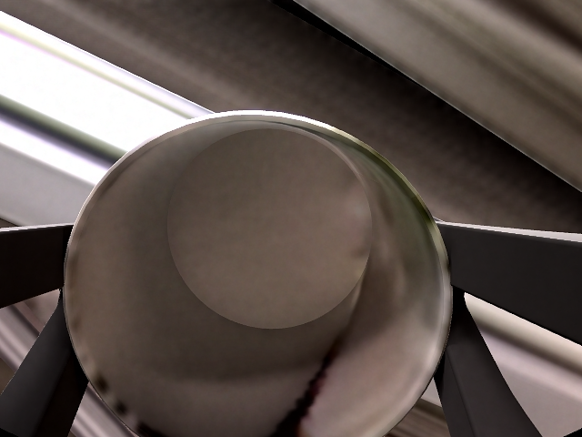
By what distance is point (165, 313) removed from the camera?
0.355 feet

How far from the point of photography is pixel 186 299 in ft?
0.398

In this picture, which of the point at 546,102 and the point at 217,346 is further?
the point at 546,102

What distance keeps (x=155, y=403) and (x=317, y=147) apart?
0.070 m

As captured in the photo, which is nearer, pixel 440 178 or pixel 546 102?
pixel 546 102

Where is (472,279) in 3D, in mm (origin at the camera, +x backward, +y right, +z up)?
(-65, 26, -9)

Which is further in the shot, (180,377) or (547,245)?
(180,377)

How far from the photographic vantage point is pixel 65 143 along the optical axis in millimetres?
180

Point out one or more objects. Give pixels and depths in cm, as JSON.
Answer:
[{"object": "grey cup", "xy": [166, 257], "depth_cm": 12.0}]

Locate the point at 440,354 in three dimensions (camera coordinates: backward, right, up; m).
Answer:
(-0.076, 0.025, -0.023)

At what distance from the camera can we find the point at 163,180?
10.5 cm

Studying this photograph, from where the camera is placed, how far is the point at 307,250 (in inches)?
4.92

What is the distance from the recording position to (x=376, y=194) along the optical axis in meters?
0.103

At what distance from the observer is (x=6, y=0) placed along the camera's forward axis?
18.6 cm

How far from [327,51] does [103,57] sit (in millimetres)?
95

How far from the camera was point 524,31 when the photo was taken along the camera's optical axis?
0.517 feet

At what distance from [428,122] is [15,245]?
180 millimetres

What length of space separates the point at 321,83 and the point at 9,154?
129 millimetres
